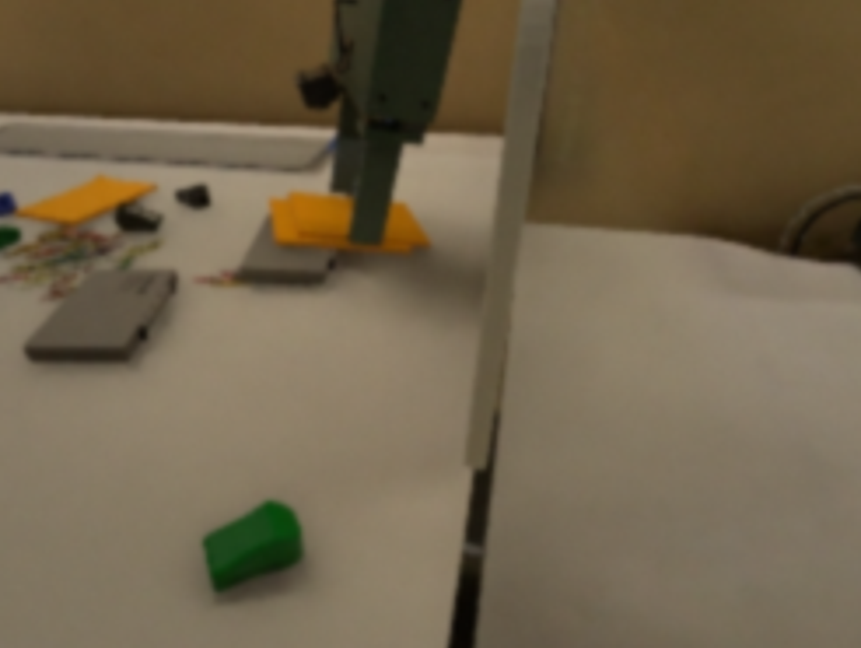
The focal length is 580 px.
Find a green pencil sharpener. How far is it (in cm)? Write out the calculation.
Location: (274, 530)
Edge pixels: (207, 559), (300, 526)
Apparent size = √((300 − 207)² + (559 − 526)²) = 99 px
True size ≈ 3.4 cm
Distance from the camera = focal length × true size ÷ apparent size = 580 × 3.4 ÷ 99 = 19.9 cm
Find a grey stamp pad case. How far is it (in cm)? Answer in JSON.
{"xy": [274, 271], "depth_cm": 38.8}
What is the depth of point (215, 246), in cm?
45.3
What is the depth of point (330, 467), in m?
0.26
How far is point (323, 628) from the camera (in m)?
0.19
